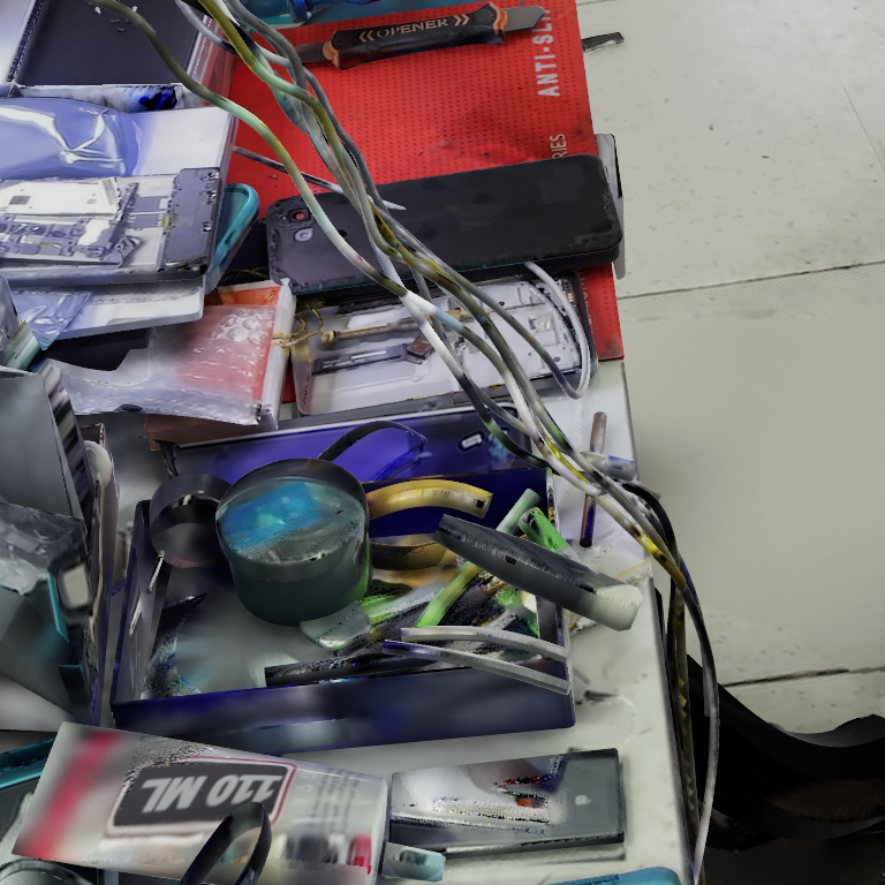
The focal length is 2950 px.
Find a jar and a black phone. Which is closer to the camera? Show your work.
Jar: at (320, 519), depth ≈ 122.4 cm
Black phone: at (507, 196), depth ≈ 142.0 cm
Depths: 122.4 < 142.0
Closer to the camera: jar
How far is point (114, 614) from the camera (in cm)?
128.5
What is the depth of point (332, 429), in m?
1.329
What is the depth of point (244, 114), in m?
1.131
